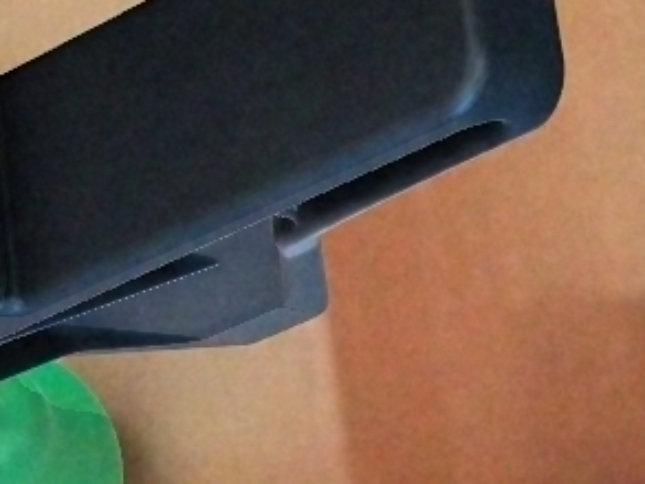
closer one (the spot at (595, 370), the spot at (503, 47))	spot at (503, 47)
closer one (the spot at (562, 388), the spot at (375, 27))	spot at (375, 27)
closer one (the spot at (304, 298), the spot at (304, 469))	spot at (304, 298)
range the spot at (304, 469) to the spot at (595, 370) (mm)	48
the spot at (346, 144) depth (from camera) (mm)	285
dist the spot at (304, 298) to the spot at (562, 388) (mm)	217
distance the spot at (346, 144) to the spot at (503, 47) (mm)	14
